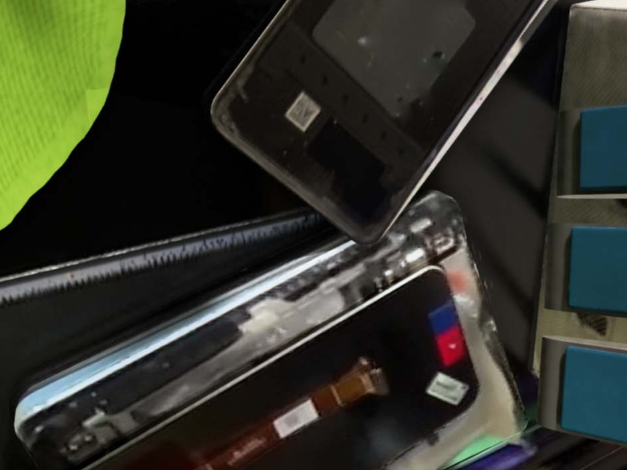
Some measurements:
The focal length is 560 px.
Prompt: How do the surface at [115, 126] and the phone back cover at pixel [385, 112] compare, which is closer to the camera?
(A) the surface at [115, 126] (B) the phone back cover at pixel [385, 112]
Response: A

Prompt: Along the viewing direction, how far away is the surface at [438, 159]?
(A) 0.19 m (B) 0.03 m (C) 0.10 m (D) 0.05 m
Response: A

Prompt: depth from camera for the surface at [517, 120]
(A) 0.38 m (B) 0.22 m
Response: B

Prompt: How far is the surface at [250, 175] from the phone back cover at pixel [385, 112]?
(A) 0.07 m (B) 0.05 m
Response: B

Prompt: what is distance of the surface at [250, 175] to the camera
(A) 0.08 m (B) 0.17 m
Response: B

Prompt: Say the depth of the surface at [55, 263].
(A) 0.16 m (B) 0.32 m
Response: A

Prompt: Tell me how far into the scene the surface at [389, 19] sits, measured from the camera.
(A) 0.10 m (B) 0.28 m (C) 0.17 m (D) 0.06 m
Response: C

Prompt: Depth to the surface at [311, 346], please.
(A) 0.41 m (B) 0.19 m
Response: B

